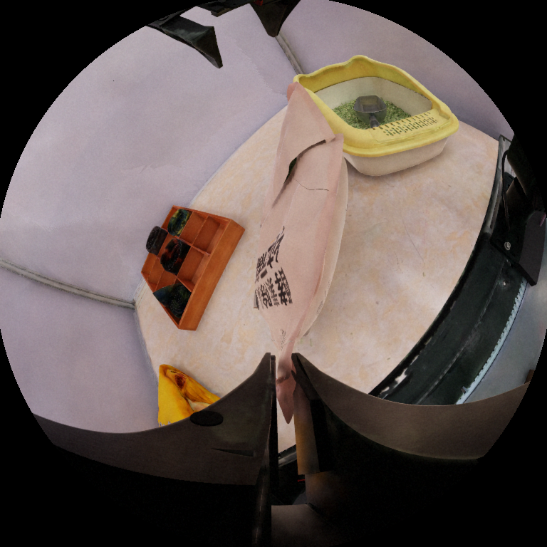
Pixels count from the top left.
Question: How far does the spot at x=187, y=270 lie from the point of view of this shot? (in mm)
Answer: 440mm

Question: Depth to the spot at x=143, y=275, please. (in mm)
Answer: 547mm

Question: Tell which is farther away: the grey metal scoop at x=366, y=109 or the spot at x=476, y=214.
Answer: the grey metal scoop at x=366, y=109

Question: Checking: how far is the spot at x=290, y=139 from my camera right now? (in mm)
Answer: 136mm

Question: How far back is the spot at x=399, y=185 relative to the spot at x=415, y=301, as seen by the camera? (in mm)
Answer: 52mm

